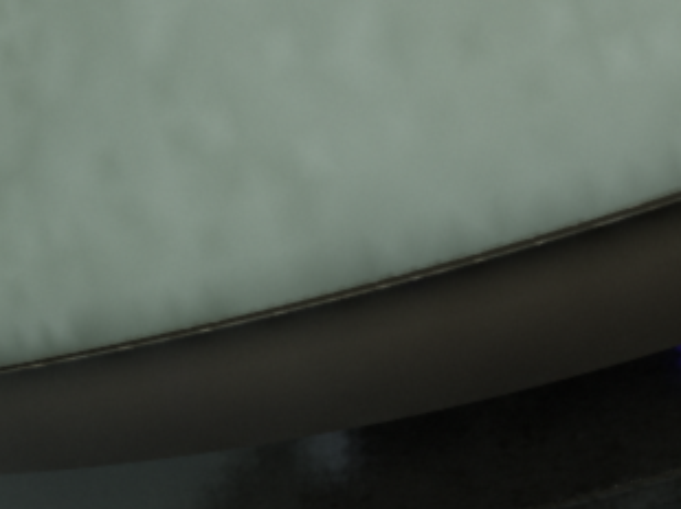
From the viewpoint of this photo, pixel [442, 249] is 37 cm away.
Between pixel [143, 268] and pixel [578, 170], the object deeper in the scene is pixel [143, 268].
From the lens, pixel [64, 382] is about 43 cm away.
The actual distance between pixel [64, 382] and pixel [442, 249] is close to 23 cm.
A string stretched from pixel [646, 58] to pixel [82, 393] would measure 36 cm.
